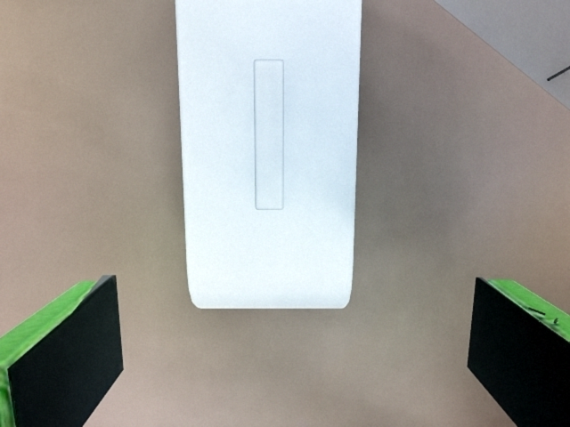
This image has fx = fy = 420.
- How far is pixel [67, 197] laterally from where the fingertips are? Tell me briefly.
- Around 0.114 m to the left.
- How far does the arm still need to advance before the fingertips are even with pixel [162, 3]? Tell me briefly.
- About 0.109 m along the axis.
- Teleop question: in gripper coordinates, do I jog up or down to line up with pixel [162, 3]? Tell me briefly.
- It's up in the gripper's frame.
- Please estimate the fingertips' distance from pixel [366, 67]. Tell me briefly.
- It's 0.138 m.
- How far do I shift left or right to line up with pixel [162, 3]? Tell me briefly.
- Roughly 0.060 m to the left for pixel [162, 3].
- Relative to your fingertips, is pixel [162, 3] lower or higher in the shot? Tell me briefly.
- Pixel [162, 3] is higher in the shot.
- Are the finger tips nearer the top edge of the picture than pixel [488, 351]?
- Yes.
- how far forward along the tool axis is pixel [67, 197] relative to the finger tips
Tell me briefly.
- About 0.109 m along the axis.
